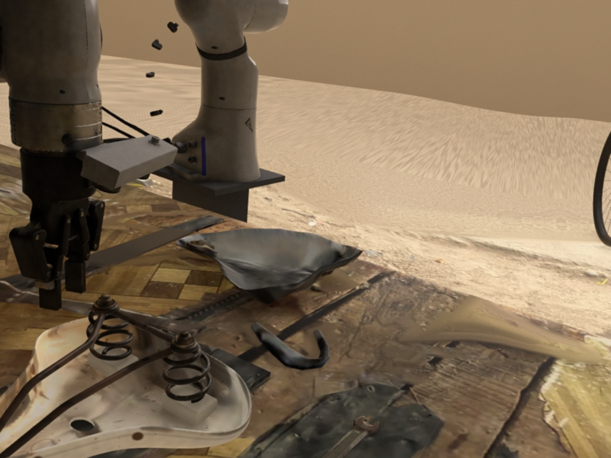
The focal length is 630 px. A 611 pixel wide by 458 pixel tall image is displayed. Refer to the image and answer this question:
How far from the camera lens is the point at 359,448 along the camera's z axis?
529 millimetres

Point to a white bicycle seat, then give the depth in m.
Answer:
[127, 368], 0.501 m

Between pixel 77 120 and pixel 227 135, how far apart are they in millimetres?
607

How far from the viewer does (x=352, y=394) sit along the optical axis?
603mm

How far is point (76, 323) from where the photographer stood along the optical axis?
24.55 inches

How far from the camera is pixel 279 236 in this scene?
0.887m

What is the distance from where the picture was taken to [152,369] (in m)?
0.589

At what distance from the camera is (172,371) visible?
0.582 metres

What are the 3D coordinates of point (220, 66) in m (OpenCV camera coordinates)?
(-0.158, -0.301, 1.174)

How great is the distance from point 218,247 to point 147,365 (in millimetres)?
330

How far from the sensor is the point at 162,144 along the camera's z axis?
697 millimetres

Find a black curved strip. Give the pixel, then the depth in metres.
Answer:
[288, 361], 0.644 metres

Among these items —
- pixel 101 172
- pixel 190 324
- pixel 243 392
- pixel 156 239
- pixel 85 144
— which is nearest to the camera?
pixel 243 392

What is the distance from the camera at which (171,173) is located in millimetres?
1266

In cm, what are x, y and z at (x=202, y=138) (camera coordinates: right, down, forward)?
(-19.8, -17.4, 121.6)

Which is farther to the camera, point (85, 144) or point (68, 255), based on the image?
point (68, 255)

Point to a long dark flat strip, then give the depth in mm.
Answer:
[161, 236], 952 mm

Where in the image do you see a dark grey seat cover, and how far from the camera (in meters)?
(267, 254), 0.887 meters

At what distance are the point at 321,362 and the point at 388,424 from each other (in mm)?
109

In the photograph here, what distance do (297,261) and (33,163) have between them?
378 mm

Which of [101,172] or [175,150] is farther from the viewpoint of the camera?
[175,150]
